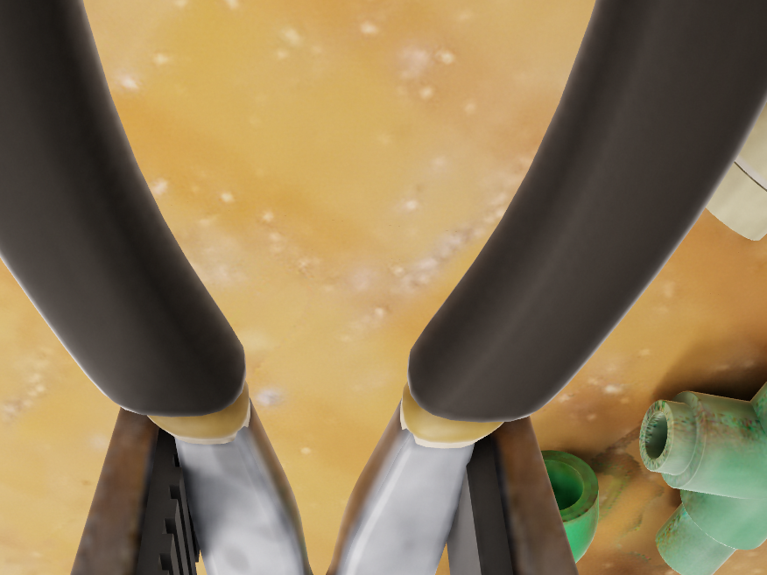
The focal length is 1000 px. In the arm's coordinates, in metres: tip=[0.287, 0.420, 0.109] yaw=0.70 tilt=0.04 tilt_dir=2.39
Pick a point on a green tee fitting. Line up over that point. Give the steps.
Green tee fitting: pixel (688, 442)
Going straight down, the gripper lands at: (324, 24)
Gap right in the picture ≈ 0.097 m
Gap up in the picture ≈ -0.108 m
Picture right, in the arm's axes = (cos(yaw), sin(yaw)) = (cos(0.70), sin(0.70)) = (0.765, 0.644)
Picture up, in the arm's axes = (-sin(yaw), cos(yaw)) = (-0.644, 0.765)
Move = gap right × picture right + gap up × picture up = 0.097 × (0.765, 0.644) + (-0.108) × (-0.644, 0.765) = (0.144, -0.020) m
New position = tip + move = (0.287, 0.420) + (0.144, -0.020) = (0.431, 0.400) m
Length of the move = √(0.144² + (-0.020)²) = 0.145 m
Lined up before the move (within 0.02 m)? 0.145 ≥ 0.02, so no
